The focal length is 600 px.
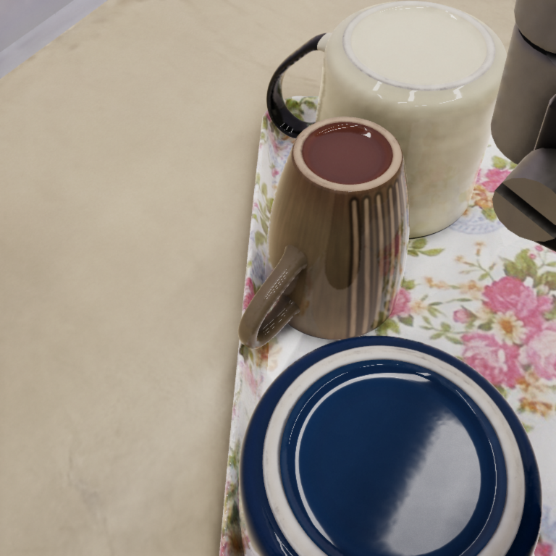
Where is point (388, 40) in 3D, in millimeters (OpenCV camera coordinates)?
(51, -109, 274)

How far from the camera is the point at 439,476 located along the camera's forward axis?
0.528ft

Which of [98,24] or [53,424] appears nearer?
[53,424]

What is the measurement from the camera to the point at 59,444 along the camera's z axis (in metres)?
0.257

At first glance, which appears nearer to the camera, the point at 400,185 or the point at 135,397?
the point at 400,185

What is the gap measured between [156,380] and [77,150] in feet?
0.547

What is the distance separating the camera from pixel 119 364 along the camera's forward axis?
10.99 inches

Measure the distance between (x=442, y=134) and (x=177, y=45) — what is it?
24.3 centimetres

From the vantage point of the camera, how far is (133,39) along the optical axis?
0.430m

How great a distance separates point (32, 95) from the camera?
0.394m

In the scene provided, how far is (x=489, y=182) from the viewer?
339mm

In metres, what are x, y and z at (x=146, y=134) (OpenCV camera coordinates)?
(-0.082, -0.089, 0.371)

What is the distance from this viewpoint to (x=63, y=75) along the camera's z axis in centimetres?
40.6

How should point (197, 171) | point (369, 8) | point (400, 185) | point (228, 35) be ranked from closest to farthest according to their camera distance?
point (400, 185) < point (369, 8) < point (197, 171) < point (228, 35)

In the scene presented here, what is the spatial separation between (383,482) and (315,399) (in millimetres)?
29

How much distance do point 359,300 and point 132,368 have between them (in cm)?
11.0

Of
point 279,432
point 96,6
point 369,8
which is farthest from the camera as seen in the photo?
point 96,6

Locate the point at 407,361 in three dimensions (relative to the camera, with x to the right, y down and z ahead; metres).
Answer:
(0.039, 0.025, 0.178)

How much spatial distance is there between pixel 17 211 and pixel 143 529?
0.192 meters

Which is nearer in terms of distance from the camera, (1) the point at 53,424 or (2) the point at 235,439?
(2) the point at 235,439

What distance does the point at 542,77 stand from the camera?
0.048 metres

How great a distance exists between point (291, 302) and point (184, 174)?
0.127 meters

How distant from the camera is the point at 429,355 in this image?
17.9 cm
